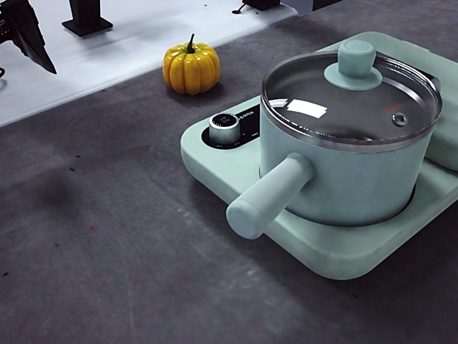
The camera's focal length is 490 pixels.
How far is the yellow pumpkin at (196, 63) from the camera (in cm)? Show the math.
Real size ≈ 8.4 cm
Opposite edges: (166, 83), (215, 51)
Size in pixels = √((215 - 166)² + (83 - 51)²) = 59 px
Depth = focal length × real size / size in pixels = 490 × 8.4 / 59 = 69.8 cm
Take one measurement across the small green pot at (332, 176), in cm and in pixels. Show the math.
Real size ≈ 14.1 cm
Opposite edges: (259, 164), (410, 195)
Size in pixels = √((410 - 259)² + (195 - 164)²) = 154 px
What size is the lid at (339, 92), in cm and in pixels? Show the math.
Real size ≈ 15.7 cm
Opposite edges: (261, 92), (439, 92)
Size in pixels = 439 - 261 = 178 px
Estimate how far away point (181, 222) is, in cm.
51.0
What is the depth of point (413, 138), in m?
0.387
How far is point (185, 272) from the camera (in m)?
0.461
